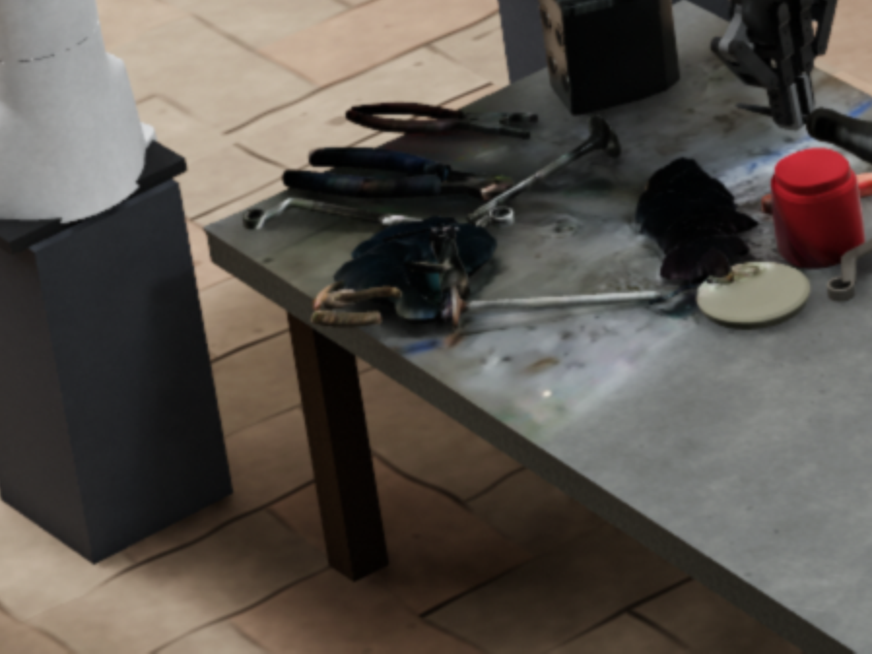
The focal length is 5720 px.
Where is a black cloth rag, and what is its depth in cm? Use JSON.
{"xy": [698, 243], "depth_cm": 432.2}
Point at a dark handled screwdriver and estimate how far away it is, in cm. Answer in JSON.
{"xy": [859, 138], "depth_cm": 416.7}
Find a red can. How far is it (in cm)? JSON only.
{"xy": [806, 198], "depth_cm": 427.1}
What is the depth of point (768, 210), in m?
4.37
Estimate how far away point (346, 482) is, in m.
4.52
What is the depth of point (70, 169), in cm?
450.9
